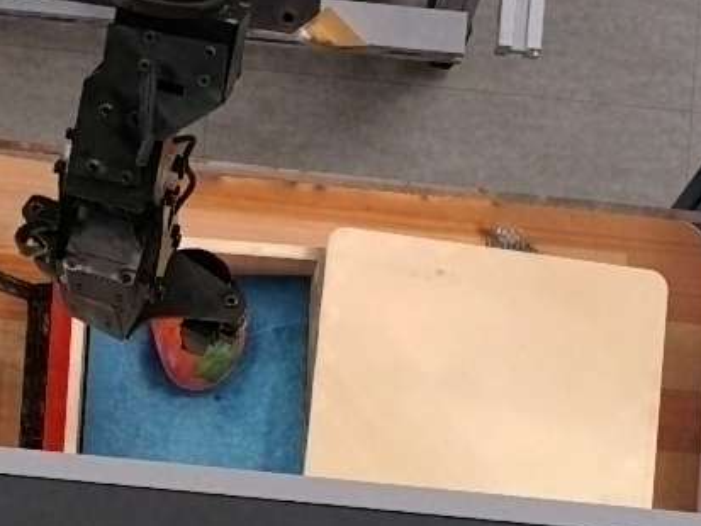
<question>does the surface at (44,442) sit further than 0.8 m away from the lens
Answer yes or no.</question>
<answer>yes</answer>
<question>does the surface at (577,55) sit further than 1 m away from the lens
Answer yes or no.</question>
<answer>yes</answer>
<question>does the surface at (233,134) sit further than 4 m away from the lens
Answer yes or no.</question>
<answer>no</answer>
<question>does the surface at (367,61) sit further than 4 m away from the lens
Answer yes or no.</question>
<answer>no</answer>
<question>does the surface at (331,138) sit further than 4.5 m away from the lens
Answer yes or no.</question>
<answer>no</answer>
